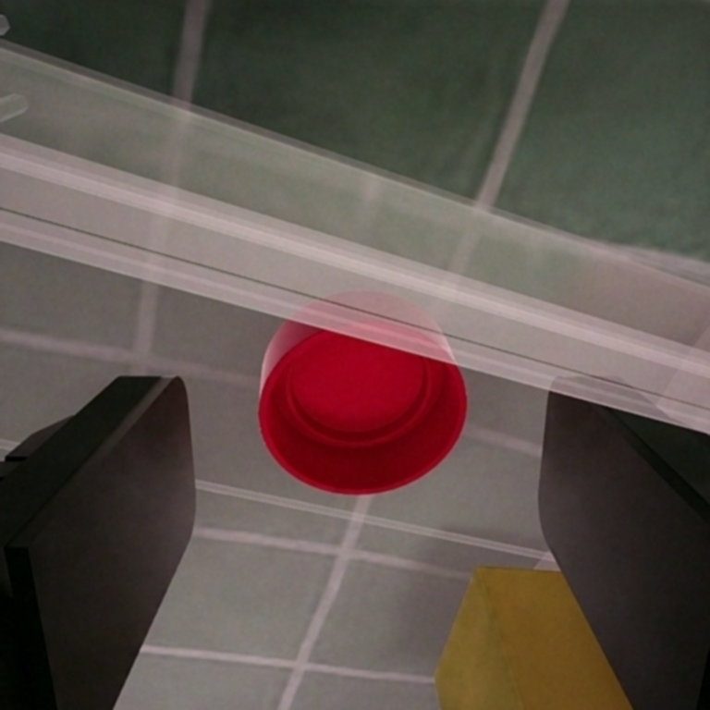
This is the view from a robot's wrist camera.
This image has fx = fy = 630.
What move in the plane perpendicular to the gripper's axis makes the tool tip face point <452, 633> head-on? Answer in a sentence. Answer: In the plane perpendicular to the gripper's axis, the tool must move to align with point <452, 633> by 1.8 cm to the right and 5.5 cm down.
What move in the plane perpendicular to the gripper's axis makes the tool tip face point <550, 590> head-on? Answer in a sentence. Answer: In the plane perpendicular to the gripper's axis, the tool must move to align with point <550, 590> by 3.4 cm to the right and 4.1 cm down.
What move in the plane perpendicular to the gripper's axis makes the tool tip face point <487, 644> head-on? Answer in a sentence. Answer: In the plane perpendicular to the gripper's axis, the tool must move to align with point <487, 644> by 2.1 cm to the right and 4.5 cm down.
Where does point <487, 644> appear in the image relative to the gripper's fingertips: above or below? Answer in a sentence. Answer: In the image, point <487, 644> is below the gripper's fingertips.
